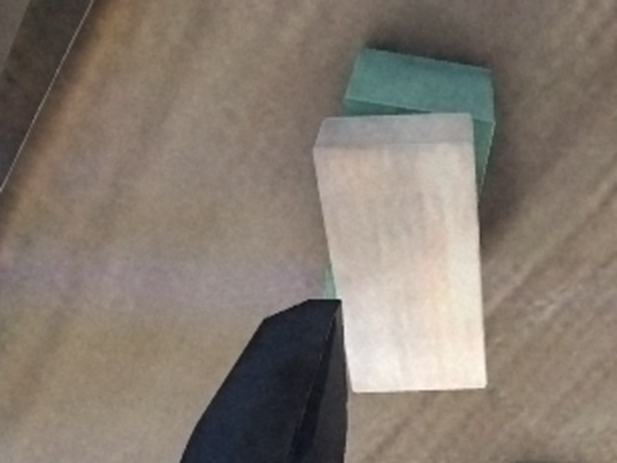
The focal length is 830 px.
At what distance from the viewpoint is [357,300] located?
0.173 metres

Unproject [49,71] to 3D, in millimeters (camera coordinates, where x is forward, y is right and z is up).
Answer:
(211, -58, 37)

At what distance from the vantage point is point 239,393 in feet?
0.394

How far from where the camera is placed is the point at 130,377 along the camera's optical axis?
25.5 cm

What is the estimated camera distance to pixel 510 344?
22.8 centimetres

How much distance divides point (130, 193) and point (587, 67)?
0.382 ft

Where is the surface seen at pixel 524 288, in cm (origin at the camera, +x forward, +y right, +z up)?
(21.8, 5.8, -1.5)

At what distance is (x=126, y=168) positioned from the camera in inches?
8.58

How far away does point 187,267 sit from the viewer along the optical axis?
0.758ft

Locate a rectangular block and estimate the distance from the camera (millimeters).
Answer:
(363, 164), 156 millimeters

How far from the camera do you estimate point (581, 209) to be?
0.203 m

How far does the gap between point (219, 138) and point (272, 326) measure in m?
0.085

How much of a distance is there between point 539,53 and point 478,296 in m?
0.059

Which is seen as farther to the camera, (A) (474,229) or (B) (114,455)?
(B) (114,455)

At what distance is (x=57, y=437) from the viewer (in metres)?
0.272

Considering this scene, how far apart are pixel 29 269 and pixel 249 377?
0.436ft
